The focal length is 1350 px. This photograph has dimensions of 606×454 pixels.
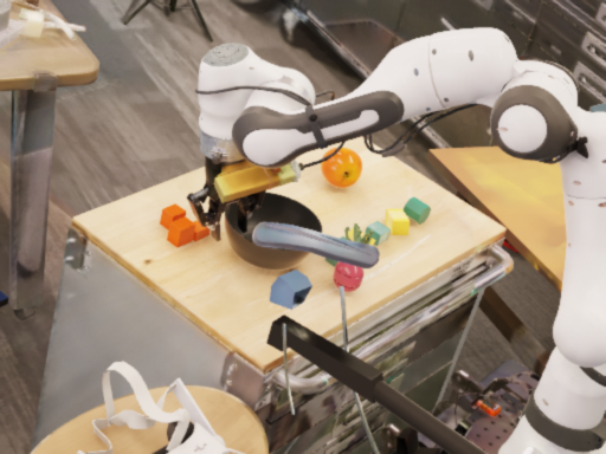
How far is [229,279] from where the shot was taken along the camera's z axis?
2.243 metres

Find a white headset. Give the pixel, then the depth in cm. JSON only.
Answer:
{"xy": [199, 438], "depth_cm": 196.4}

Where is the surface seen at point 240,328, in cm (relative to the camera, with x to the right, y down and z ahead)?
(-9.9, 16.1, 214.5)

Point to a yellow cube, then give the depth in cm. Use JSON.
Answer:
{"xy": [403, 227], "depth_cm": 246.7}

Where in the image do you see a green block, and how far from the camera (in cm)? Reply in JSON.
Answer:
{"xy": [418, 215], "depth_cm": 250.3}

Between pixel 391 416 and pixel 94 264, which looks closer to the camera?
pixel 94 264

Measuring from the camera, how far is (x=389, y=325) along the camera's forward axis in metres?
2.353

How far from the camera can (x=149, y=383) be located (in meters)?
2.284

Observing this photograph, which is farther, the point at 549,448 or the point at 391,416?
the point at 391,416

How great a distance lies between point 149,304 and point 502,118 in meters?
0.694

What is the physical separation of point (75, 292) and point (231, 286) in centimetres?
29.9

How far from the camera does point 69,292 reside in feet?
7.719

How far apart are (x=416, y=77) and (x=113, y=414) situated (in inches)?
26.72

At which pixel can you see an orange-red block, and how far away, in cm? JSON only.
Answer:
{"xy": [187, 227], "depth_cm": 227.2}

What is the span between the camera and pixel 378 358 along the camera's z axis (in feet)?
7.845

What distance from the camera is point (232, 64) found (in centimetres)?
201.8

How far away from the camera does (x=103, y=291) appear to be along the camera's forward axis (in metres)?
2.289

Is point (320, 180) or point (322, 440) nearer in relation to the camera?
point (322, 440)

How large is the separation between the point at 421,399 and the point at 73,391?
0.699 metres

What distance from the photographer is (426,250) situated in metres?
2.459

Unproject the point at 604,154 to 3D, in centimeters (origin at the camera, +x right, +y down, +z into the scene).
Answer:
(42.1, -10.2, 188.9)
